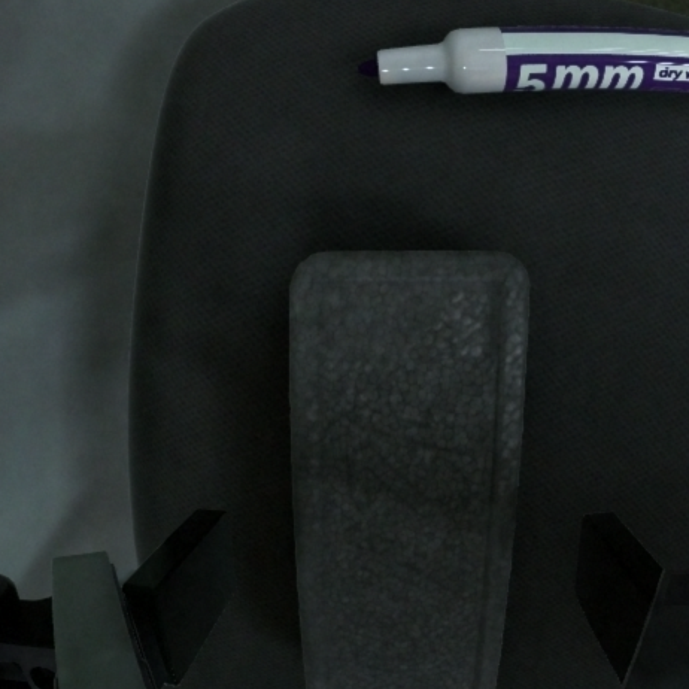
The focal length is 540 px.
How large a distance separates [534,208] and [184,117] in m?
0.10

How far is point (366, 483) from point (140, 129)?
8.34 inches

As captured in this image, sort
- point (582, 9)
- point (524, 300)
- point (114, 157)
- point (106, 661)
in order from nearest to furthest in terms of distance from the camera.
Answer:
point (106, 661)
point (524, 300)
point (582, 9)
point (114, 157)

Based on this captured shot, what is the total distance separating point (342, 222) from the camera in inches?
5.28

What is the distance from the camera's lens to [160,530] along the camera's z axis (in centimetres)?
15.3

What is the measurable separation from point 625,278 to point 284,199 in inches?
3.62

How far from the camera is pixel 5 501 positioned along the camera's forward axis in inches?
8.42

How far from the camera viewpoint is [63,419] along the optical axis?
0.822 feet

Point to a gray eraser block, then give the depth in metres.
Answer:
(400, 545), 0.114 metres

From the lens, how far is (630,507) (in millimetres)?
134

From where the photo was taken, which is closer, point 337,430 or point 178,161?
point 337,430

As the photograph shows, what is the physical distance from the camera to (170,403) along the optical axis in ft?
0.48

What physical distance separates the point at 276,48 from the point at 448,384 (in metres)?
0.10

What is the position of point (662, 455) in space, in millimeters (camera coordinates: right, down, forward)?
(88, 33, 131)

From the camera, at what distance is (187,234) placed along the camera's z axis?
138 millimetres

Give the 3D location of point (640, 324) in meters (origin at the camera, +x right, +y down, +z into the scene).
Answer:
(0.078, -0.004, 0.128)

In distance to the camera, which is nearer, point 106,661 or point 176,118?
point 106,661

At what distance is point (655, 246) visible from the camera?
12.5cm
